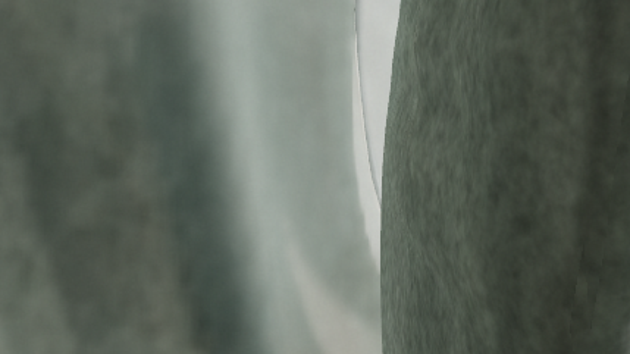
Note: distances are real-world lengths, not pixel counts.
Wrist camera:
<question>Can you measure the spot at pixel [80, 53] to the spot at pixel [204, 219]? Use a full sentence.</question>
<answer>A straight line from the spot at pixel [80, 53] to the spot at pixel [204, 219] would be 69 mm long.</answer>
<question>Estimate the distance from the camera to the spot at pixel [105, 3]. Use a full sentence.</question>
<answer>The distance from the camera to the spot at pixel [105, 3] is 173 mm.</answer>
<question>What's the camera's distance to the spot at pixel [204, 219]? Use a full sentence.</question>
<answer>Looking through the camera, the spot at pixel [204, 219] is about 218 mm away.</answer>
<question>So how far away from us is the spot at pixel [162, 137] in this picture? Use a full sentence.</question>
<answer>Relative to the camera, the spot at pixel [162, 137] sits at a depth of 194 mm.</answer>
